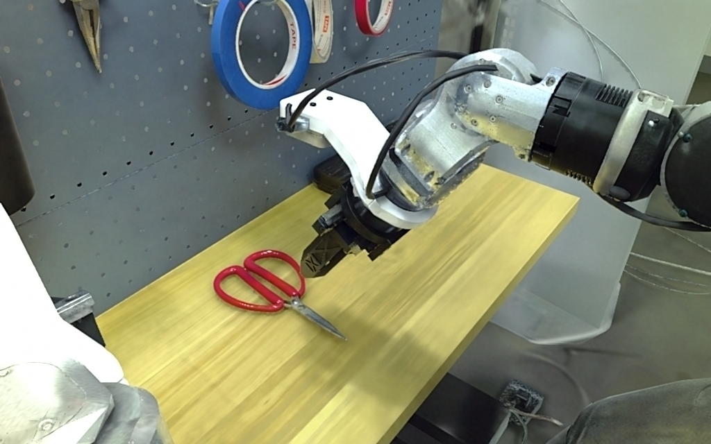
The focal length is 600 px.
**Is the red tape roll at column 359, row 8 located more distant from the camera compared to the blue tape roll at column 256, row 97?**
yes

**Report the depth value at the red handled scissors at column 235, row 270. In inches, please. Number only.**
25.0

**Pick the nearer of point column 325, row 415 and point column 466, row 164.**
point column 466, row 164

